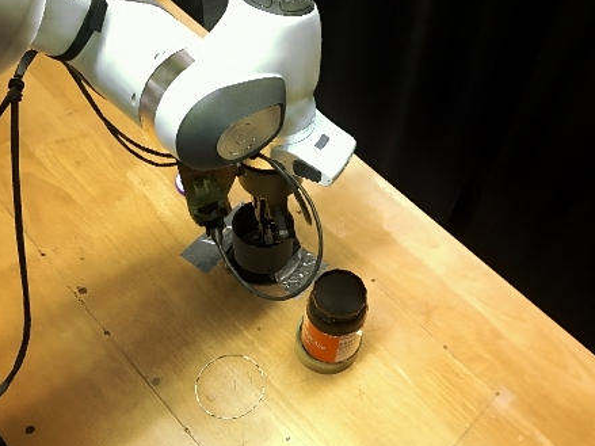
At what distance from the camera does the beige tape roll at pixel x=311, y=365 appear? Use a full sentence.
From where the picture was taken, the beige tape roll at pixel x=311, y=365 is about 71.6 centimeters away.
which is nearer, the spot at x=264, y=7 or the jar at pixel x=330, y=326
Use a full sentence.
In the comparison between the spot at x=264, y=7 and the jar at pixel x=330, y=326, the closer to the camera is the spot at x=264, y=7.
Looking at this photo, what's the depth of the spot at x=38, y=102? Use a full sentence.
Along the camera's viewing axis, the spot at x=38, y=102 is 98.0 centimeters out.
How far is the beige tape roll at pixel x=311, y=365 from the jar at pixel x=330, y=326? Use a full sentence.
As the crow flies, the beige tape roll at pixel x=311, y=365 to the jar at pixel x=330, y=326 is 9.8 centimeters.
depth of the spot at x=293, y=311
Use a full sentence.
From the viewpoint of this photo, the spot at x=293, y=311 is 77.5 centimeters away.
